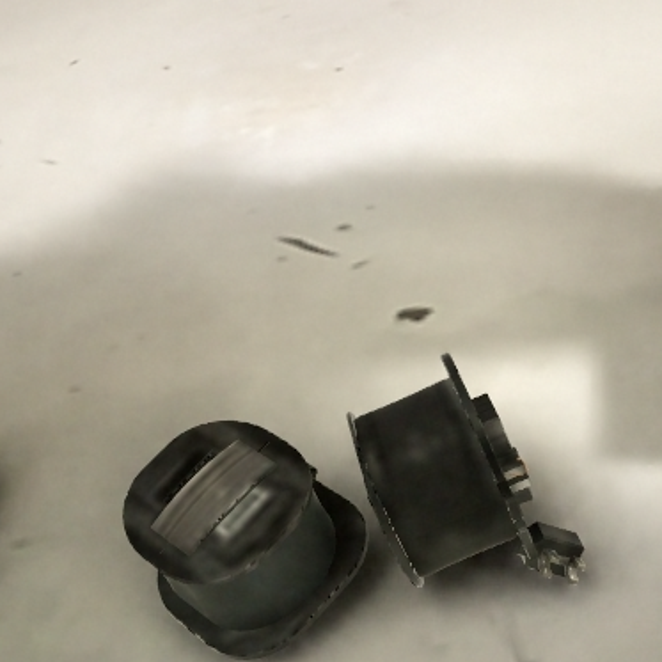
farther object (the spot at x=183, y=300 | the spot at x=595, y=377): spot at x=183, y=300
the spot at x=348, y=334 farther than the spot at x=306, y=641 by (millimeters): 61
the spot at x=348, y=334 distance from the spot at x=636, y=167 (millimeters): 84
